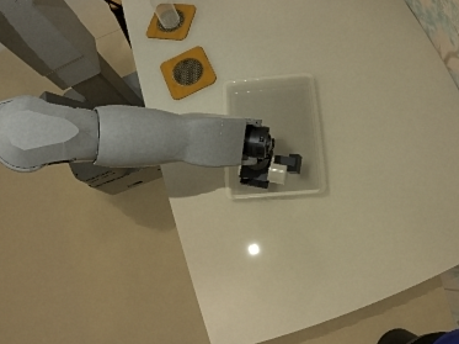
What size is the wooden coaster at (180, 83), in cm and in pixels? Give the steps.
Actual size ≈ 14.4 cm
Opposite edges: (166, 84), (208, 62)
Size in the image = sqrt((208 - 166)^2 + (84 - 62)^2) = 47 px
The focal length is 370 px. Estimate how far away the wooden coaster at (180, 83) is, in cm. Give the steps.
Depth = focal length * actual size / size in the image = 370 * 14.4 / 47 = 113.4 cm
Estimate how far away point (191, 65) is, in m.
1.106
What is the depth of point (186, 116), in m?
0.655
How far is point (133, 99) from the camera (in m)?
1.526
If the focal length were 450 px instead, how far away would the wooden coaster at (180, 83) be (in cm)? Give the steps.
Depth = focal length * actual size / size in the image = 450 * 14.4 / 47 = 137.9 cm
